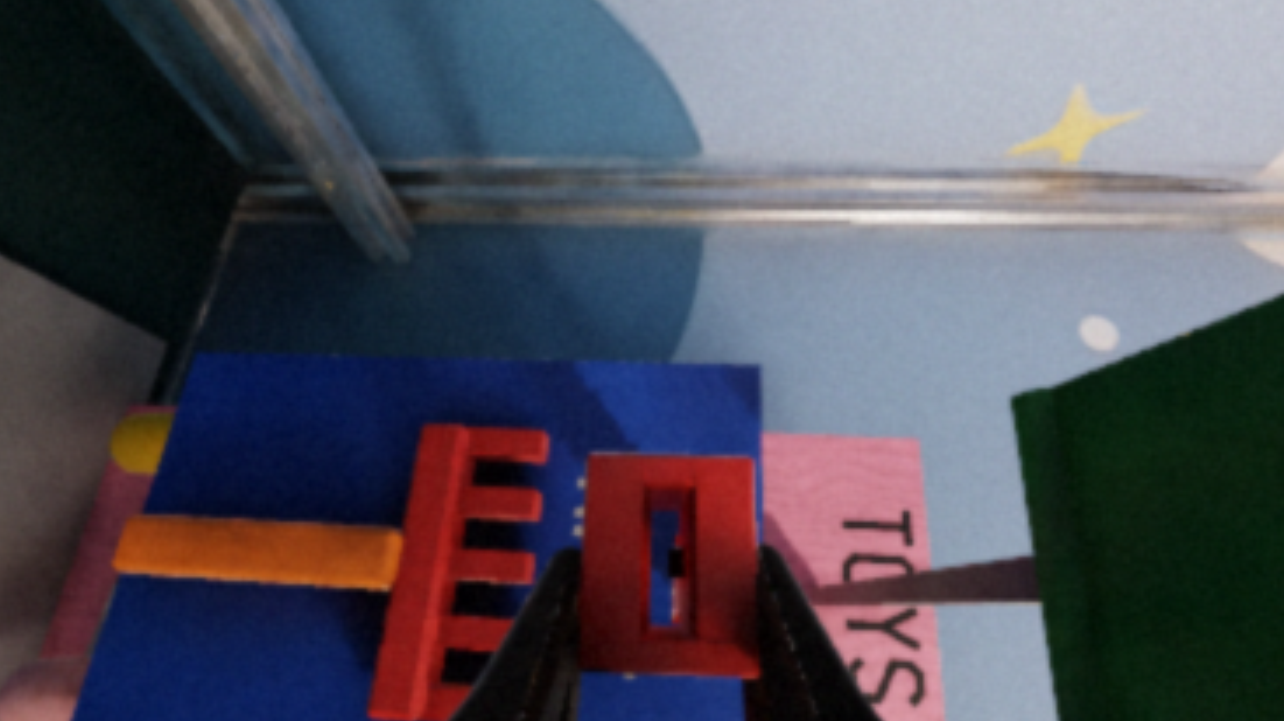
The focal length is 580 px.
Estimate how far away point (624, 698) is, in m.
0.152
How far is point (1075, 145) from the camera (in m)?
0.383
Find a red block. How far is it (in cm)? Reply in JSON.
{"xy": [610, 607], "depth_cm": 8.9}
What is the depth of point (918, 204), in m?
0.399
